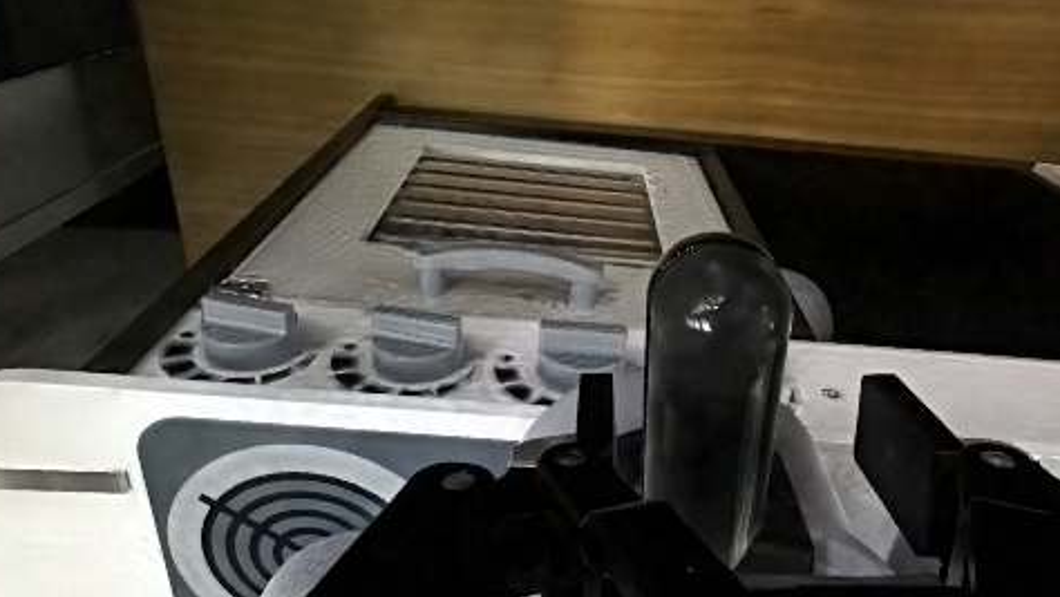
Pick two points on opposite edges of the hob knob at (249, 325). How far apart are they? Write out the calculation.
Physical size ~ 3.0 cm
Edges: (249, 297), (249, 368)
Size in pixels = 368 - 297 = 71 px
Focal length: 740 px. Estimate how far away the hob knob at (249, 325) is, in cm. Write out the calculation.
Distance = focal length * physical size / size in pixels = 740 * 3.0 / 71 = 31.3 cm
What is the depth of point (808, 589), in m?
0.094
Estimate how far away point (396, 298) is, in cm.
38.1
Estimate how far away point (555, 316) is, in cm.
38.3
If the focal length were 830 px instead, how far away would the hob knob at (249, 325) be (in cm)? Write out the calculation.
Distance = focal length * physical size / size in pixels = 830 * 3.0 / 71 = 35.1 cm
